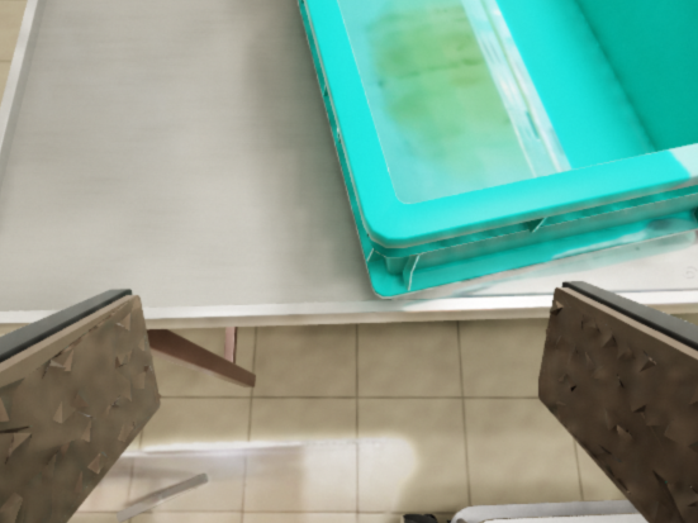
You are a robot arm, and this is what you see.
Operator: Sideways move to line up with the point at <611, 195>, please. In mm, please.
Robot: right: 138mm
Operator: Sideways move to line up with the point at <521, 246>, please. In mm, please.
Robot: right: 140mm
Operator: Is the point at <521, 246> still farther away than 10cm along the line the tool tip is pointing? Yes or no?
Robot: yes
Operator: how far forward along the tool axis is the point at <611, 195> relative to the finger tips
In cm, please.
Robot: 14.1cm
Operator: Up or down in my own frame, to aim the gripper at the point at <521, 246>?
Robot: down
